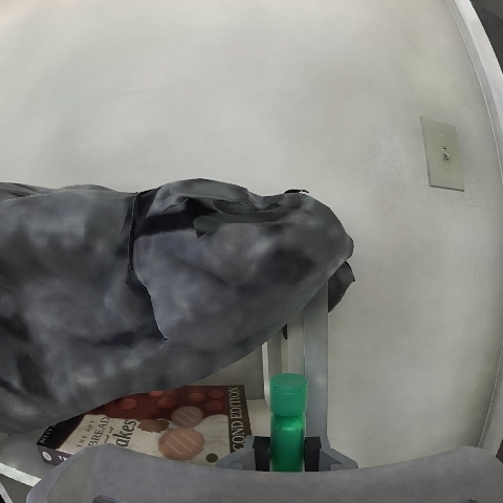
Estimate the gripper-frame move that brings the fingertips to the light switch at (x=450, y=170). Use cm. Move the gripper 26.6 centimetres to the right, 27.9 centimetres up and 22.1 centimetres forward.
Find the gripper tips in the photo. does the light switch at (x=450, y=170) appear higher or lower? In the photo, the light switch at (x=450, y=170) appears higher than the gripper tips.
